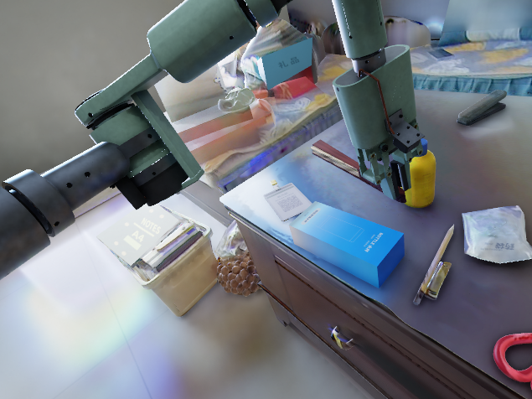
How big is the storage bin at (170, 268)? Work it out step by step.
True span ≈ 48.1 cm
Opposite edges: (132, 210), (208, 291)
Span in the image = √((208 − 132)² + (291 − 210)²) = 111 px
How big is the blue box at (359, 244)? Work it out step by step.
True span ≈ 18.2 cm
Opposite edges: (301, 213), (397, 264)
Span in the image = √((397 − 301)² + (264 − 213)²) = 109 px
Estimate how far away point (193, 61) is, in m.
0.304
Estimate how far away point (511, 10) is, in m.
1.296
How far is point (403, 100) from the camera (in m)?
0.385
